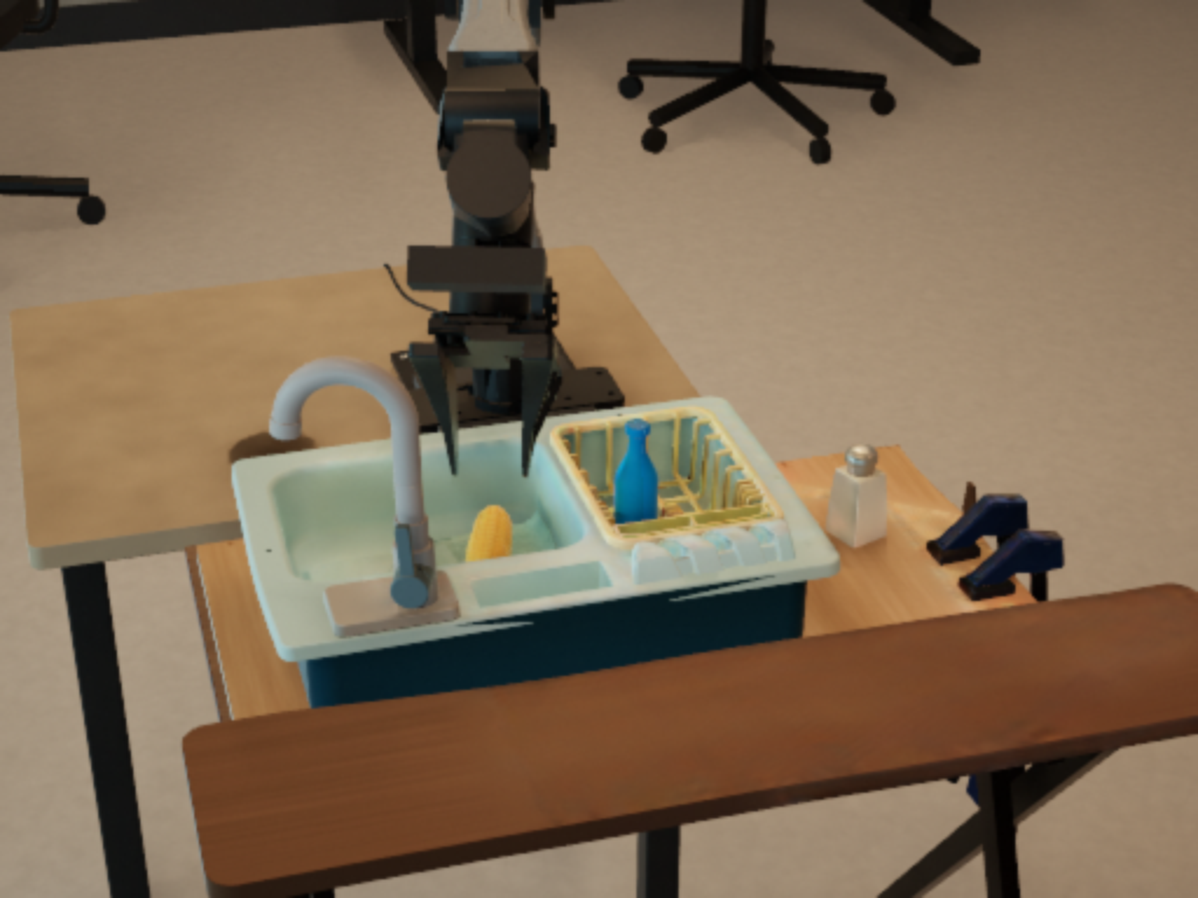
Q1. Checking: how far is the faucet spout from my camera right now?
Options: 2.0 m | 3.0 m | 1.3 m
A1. 1.3 m

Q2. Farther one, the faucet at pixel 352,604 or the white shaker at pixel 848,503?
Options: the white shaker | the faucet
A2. the white shaker

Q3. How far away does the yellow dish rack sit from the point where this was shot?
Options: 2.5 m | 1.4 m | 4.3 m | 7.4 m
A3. 1.4 m

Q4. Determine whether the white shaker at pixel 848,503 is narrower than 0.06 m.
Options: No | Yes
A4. Yes

